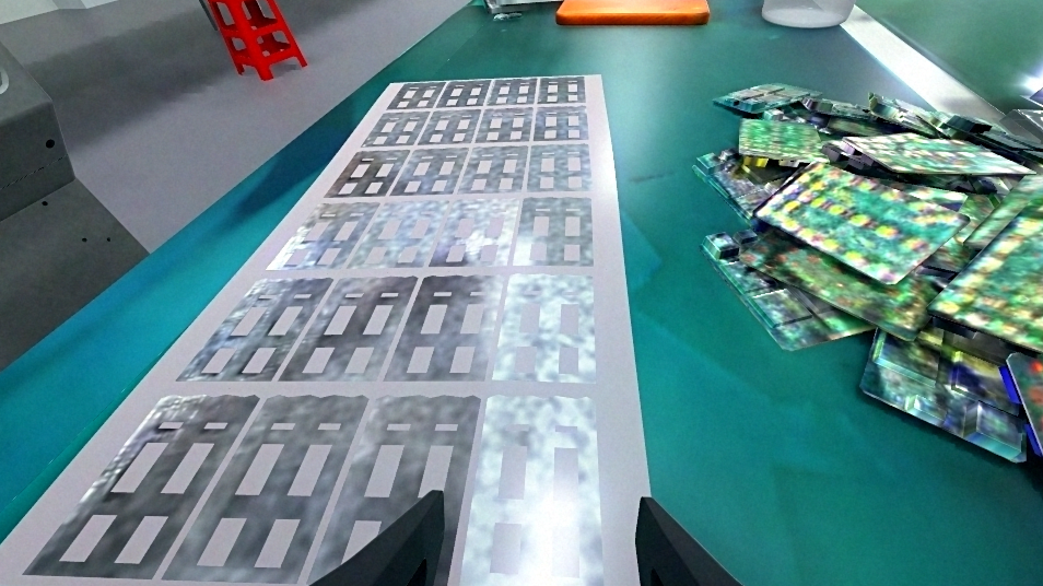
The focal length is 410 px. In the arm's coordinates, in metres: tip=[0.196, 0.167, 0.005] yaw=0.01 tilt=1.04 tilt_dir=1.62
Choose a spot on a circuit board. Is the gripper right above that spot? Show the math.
Circuit board: at (792, 150)
Where the gripper would land: (541, 531)
Gap right in the image ≈ 0.124 m
Gap up in the image ≈ 0.184 m
Image right, in the arm's axes = (cos(yaw), sin(yaw)) = (cos(0.01), sin(0.01)) = (1.000, 0.010)
Image up, in the arm's axes = (-sin(yaw), cos(yaw)) = (-0.010, 1.000)
Move = gap right × image right + gap up × image up = 0.124 × (1.000, 0.010) + 0.184 × (-0.010, 1.000) = (0.122, 0.185) m
Goal = tip + move = (0.196, 0.167) + (0.122, 0.185) = (0.318, 0.352) m
Distance to move = √(0.122² + 0.185²) = 0.222 m
Lined up (within 0.02 m)? 0.222 ≥ 0.02, so no
